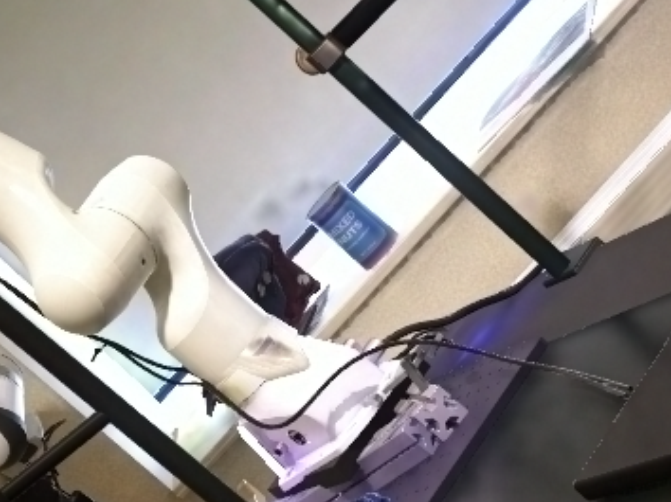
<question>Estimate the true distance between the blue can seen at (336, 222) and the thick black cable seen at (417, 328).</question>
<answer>0.69 m</answer>
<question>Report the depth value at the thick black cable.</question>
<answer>3.15 m</answer>
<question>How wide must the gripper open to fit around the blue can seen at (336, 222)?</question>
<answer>0.07 m</answer>
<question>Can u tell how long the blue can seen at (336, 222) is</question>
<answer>0.12 m</answer>
